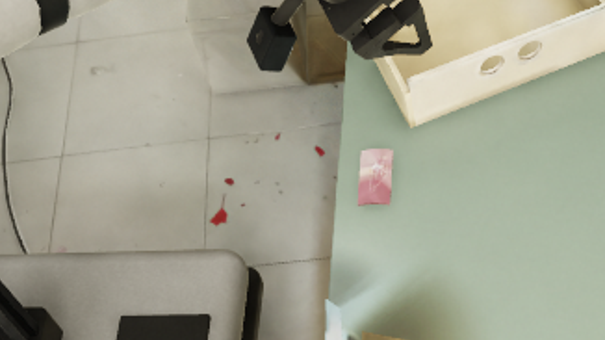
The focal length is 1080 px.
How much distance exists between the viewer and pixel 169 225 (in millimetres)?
2078

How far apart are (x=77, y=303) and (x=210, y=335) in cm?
24.0

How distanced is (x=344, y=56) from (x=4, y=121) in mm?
723

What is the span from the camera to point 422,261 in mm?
1006

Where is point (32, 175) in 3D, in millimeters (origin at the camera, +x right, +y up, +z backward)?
(-543, -11, -2208)

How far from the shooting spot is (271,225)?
6.682 ft

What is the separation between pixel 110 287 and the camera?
5.888 feet

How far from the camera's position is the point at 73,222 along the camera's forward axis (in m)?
2.12

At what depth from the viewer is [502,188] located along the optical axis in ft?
3.40

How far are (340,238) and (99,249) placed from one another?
1.13 meters

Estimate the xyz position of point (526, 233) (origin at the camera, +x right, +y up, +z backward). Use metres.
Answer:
(0.210, -0.059, -1.003)

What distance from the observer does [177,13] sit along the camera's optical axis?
94.31 inches

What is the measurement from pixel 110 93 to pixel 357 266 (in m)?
1.38

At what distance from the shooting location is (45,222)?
2.14 metres

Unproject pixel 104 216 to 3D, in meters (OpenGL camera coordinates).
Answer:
(-0.383, -0.090, -2.118)

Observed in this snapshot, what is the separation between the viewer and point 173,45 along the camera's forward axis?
92.26 inches
